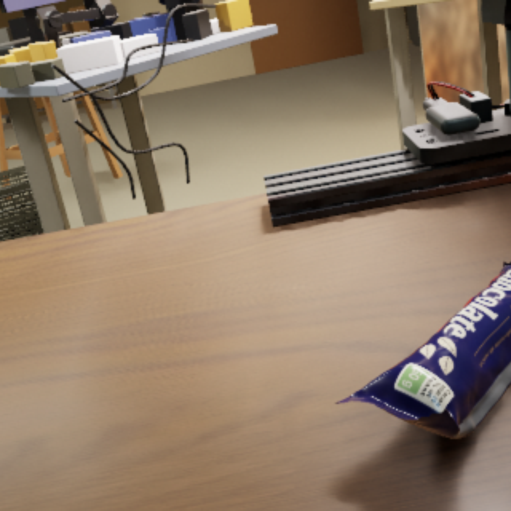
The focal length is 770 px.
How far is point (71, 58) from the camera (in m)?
1.786
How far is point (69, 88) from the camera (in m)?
1.651
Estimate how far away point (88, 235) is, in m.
0.564
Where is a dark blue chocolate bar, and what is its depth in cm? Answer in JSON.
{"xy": [428, 390], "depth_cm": 25.0}
